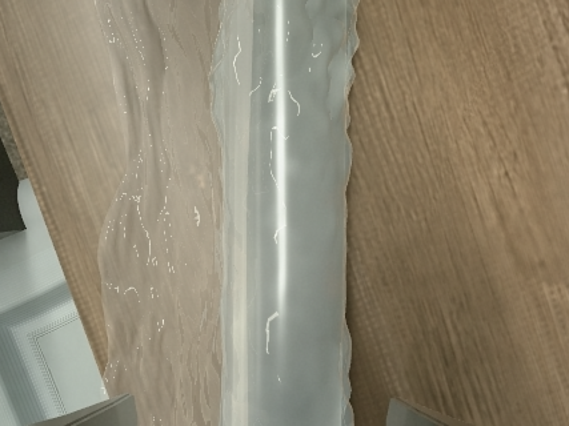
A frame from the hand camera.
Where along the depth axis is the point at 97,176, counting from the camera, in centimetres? 21.4 centimetres.
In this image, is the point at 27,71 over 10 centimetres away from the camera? Yes.
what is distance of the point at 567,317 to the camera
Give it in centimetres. 22.0 centimetres.
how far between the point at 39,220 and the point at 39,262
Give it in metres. 0.056 metres.
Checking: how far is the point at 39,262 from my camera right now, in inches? 27.7 inches.
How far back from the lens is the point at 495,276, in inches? 8.6 inches.
